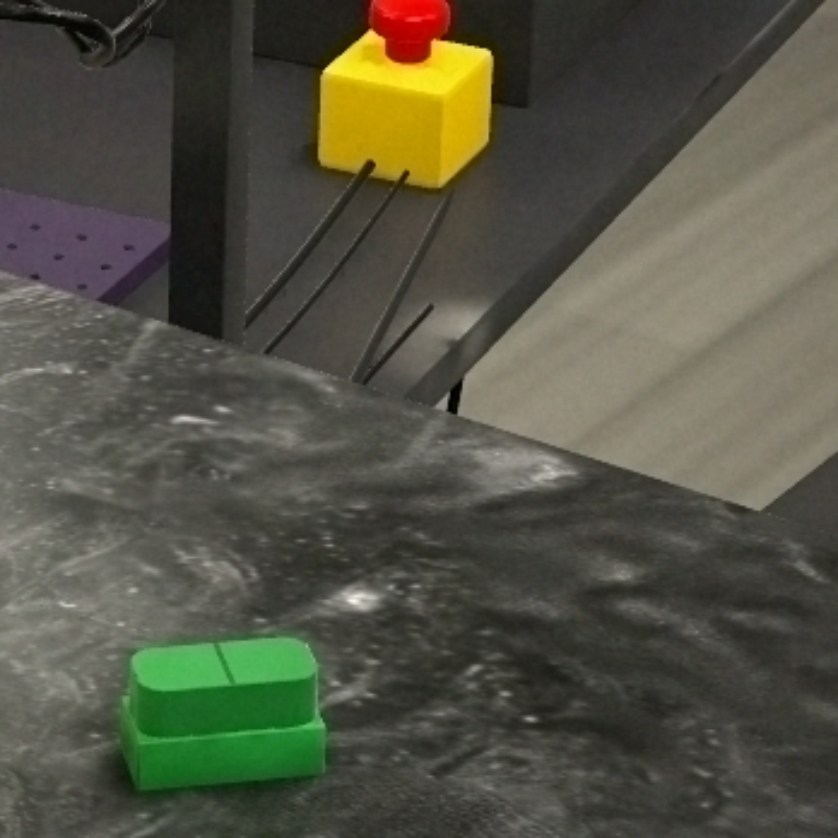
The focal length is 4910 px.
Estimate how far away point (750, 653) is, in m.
1.69
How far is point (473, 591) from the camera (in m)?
1.72
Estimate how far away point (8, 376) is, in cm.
186.7
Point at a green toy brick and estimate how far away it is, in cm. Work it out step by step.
Pixel: (263, 711)
Edge pixels: (120, 722), (315, 704)
Span in pixels = sqrt((315 - 120)**2 + (722 - 704)**2) = 196 px
Real span ~ 6.4 cm
Distance = focal length * real span / span in pixels = 4910 * 6.4 / 196 = 160.3 cm
